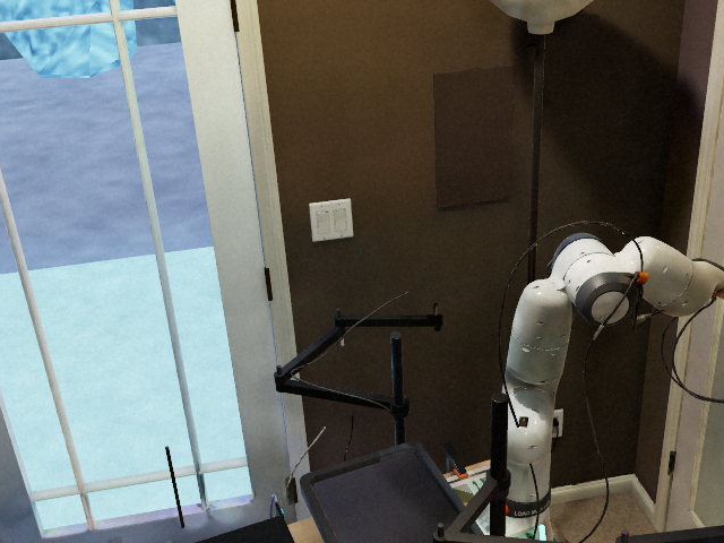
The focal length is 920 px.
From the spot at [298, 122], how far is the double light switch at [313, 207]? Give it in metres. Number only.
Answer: 0.24
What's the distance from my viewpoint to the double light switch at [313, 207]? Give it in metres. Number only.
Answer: 2.47
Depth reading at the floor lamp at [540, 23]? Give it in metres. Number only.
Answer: 2.07
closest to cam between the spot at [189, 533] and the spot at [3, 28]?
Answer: spot at [3, 28]
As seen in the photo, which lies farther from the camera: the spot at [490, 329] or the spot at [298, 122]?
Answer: spot at [490, 329]
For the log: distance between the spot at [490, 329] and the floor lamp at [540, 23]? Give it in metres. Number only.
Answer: 1.02
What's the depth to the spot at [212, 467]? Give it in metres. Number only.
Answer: 2.84
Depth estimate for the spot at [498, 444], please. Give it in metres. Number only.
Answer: 1.55
